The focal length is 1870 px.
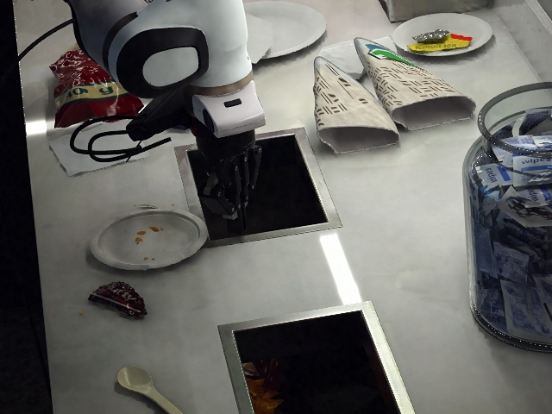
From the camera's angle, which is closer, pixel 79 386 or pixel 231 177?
pixel 79 386

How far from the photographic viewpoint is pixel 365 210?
242.8 centimetres

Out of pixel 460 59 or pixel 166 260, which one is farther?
pixel 460 59

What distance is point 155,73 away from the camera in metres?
2.18

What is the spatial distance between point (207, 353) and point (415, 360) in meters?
0.24

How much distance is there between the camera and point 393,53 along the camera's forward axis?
2.65m

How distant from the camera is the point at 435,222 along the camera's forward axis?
93.84 inches

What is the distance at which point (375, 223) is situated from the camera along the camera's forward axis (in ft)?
7.86

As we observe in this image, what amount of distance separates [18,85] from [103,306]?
1426mm

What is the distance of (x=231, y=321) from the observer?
222.7cm

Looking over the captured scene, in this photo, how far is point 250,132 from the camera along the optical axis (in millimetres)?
2299

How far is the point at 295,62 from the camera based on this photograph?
2.83 m

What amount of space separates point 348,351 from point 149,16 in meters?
0.78

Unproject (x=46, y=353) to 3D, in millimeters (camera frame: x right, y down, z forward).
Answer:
(-465, 296, 3778)

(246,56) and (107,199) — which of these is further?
(107,199)

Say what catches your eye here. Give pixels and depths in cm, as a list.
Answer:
- yellow wrapper [451, 39]: 283.8 cm
- beige spoon [144, 382]: 212.5 cm
- foil wrapper [429, 35]: 283.9 cm
- white plate [172, 238]: 240.5 cm

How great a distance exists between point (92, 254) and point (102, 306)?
0.357 feet

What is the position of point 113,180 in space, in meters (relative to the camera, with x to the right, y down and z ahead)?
(-0.223, -0.036, 2.558)
